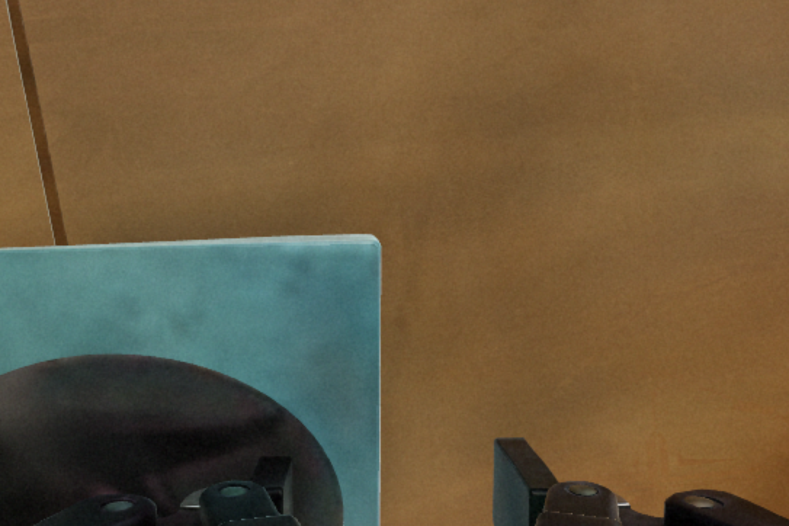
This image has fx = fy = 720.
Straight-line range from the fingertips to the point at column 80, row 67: 195 mm.
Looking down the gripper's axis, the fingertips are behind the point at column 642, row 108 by 112 mm.
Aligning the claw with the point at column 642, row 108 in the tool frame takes 97 mm to the right and 104 mm up.
